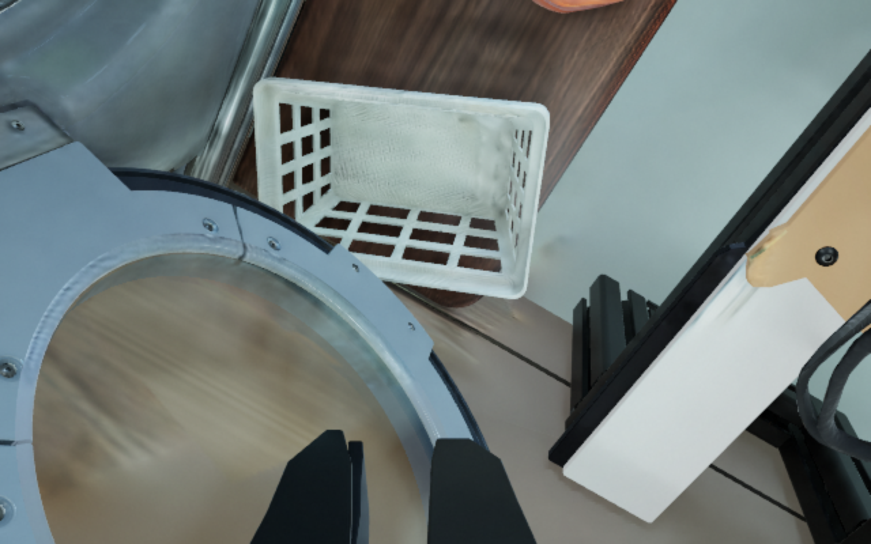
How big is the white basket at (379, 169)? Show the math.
True size: about 14.7 cm
Opposite edges: (257, 174), (538, 202)
Apparent size = sqrt((538 - 257)^2 + (202 - 174)^2) = 282 px
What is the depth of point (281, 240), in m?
0.31
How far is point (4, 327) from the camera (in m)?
0.19
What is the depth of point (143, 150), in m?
0.32
